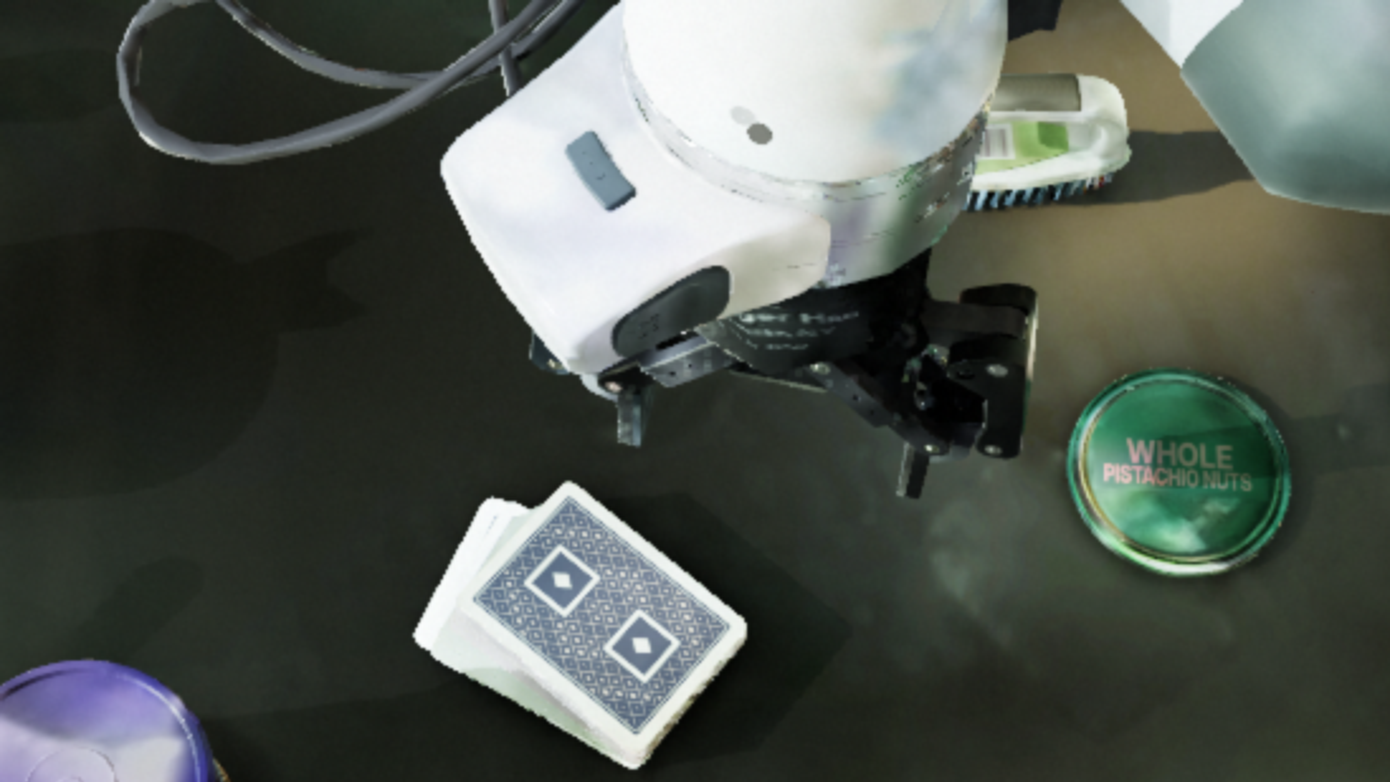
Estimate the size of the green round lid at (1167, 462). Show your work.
Real size ~ 8.8 cm
Opposite edges: (1099, 393), (1257, 552)
Size in pixels = sqrt((1257 - 1099)**2 + (552 - 393)**2) = 224 px
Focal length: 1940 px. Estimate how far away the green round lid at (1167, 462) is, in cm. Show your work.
Distance = focal length * real size / size in pixels = 1940 * 8.8 / 224 = 76.2 cm
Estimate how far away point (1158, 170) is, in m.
0.818
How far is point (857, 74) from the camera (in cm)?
39.8
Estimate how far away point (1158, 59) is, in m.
0.841
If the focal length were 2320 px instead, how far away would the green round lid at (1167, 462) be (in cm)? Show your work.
Distance = focal length * real size / size in pixels = 2320 * 8.8 / 224 = 91.1 cm
